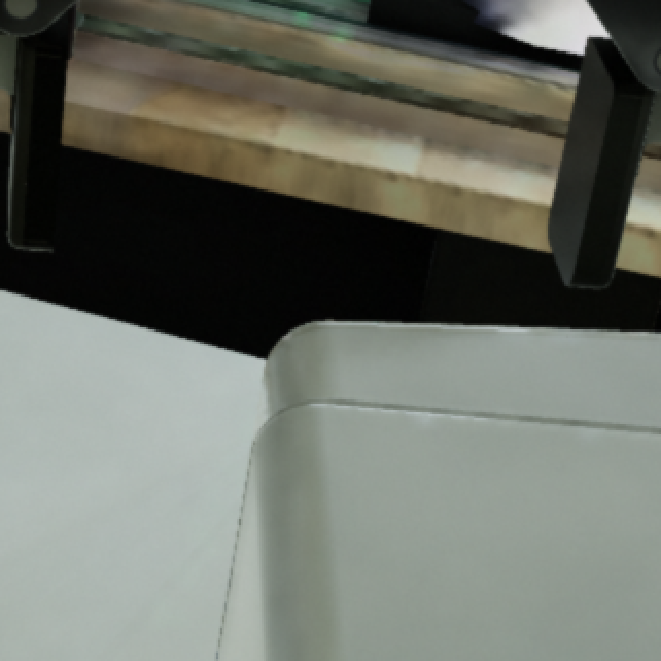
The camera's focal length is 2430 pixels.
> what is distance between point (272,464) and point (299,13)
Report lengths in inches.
28.7 inches
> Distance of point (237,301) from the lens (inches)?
43.0 inches
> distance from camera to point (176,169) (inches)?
41.1 inches
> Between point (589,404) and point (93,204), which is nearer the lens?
point (589,404)
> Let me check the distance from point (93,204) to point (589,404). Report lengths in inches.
29.1 inches
